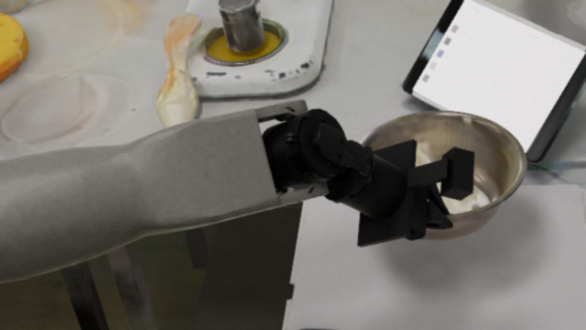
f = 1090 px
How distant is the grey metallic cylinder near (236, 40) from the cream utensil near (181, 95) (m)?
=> 0.13 m
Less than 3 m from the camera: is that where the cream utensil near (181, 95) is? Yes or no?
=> yes
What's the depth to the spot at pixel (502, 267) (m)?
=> 1.24 m
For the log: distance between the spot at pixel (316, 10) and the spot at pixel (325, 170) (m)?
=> 0.73 m
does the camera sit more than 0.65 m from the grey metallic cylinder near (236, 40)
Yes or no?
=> yes
